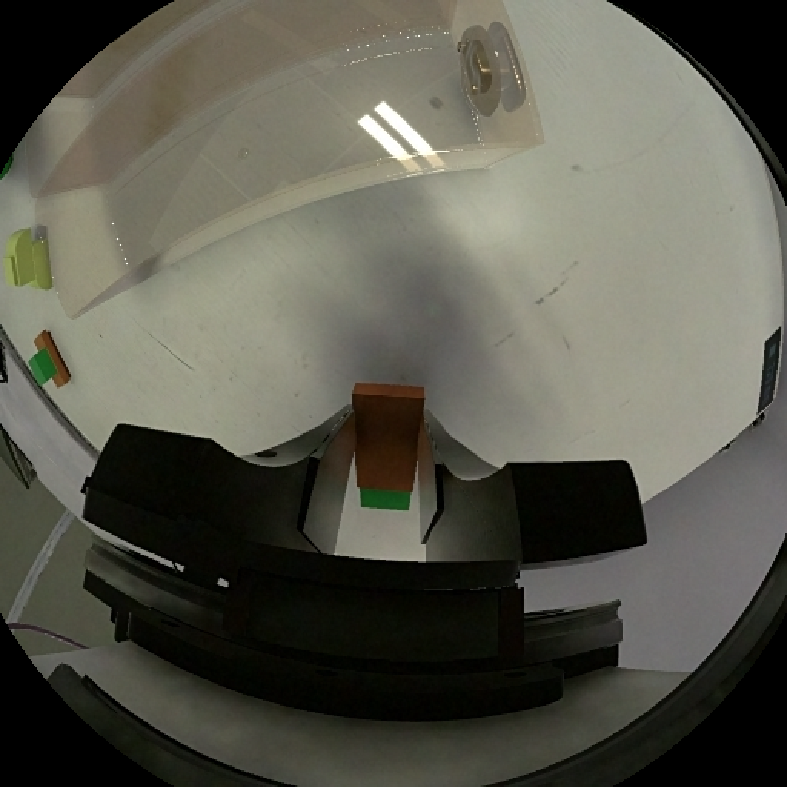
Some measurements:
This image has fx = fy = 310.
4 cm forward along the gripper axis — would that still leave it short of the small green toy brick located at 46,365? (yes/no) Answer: no
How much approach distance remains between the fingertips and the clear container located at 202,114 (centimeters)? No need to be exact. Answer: 9 cm
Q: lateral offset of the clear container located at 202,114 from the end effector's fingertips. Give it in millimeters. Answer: 105 mm left
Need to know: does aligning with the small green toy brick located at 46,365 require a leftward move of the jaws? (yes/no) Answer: yes
